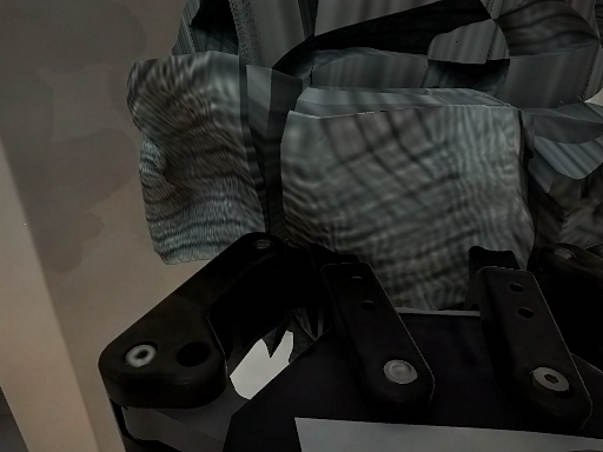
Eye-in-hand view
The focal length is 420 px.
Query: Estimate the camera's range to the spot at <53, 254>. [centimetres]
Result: 21.8
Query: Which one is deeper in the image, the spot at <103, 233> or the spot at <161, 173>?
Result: spot at <103, 233>
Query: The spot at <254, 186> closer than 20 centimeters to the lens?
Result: Yes.
